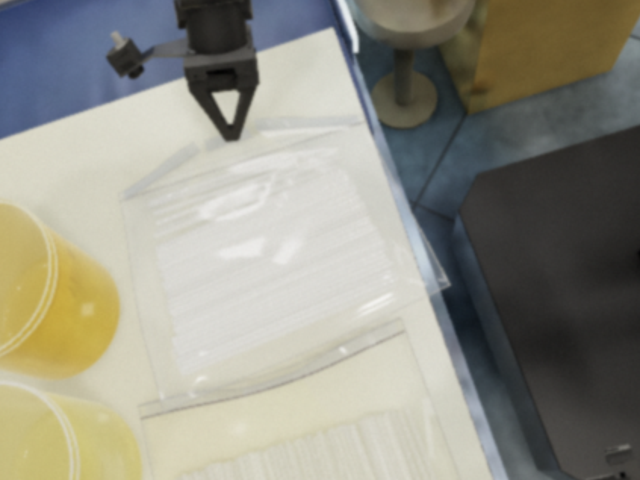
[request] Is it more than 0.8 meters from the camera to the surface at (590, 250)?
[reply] Yep
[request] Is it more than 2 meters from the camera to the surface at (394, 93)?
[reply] Nope
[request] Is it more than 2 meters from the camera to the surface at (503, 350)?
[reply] Nope
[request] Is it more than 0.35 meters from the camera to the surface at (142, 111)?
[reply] Yep
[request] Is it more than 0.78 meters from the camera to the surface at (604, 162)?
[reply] Yep
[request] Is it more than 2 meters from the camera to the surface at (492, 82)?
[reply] Nope
